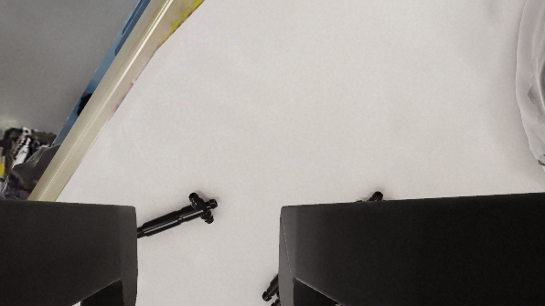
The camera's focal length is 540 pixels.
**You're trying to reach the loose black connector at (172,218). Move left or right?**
Hmm, left.

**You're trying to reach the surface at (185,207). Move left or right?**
Hmm, left.

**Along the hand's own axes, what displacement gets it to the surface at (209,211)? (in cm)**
You'd move 0.1cm to the right, 7.0cm down and 19.6cm forward.

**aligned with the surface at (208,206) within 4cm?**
no

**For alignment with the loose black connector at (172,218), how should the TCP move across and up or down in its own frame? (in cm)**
Shift 2.0cm to the left and 7.4cm down.

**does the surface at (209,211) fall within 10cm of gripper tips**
no

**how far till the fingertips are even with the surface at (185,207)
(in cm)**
19.7cm in the pointing direction.

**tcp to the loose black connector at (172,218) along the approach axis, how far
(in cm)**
19.6cm ahead.

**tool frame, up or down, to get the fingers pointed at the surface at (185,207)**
In the end effector's frame, the vertical direction toward the surface at (185,207) is down.

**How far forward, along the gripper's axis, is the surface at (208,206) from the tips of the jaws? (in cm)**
Estimated 19.3cm.

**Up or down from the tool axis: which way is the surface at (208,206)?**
For pointing at the surface at (208,206), the required vertical shift in the end effector's frame is down.

